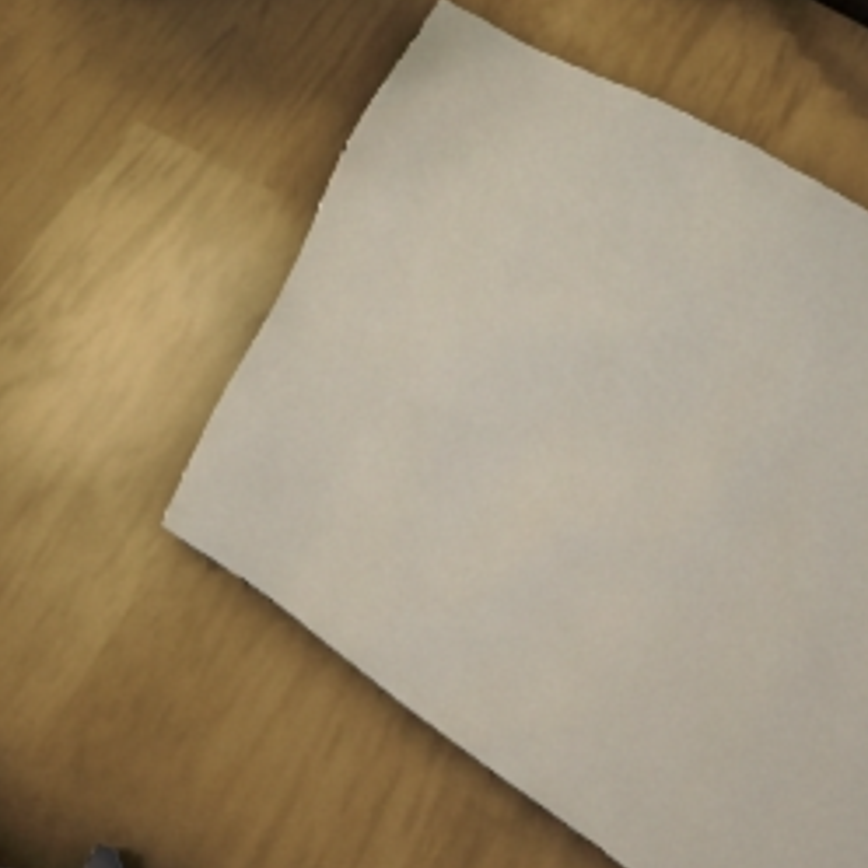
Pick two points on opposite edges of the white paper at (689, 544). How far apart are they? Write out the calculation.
Real size ≈ 13.6 cm
Edges: (550, 811), (864, 210)
Size in the image = √((864 - 550)² + (811 - 210)²) = 678 px
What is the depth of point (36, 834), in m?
0.118
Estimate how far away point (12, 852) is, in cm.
11.7
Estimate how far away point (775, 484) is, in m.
0.132
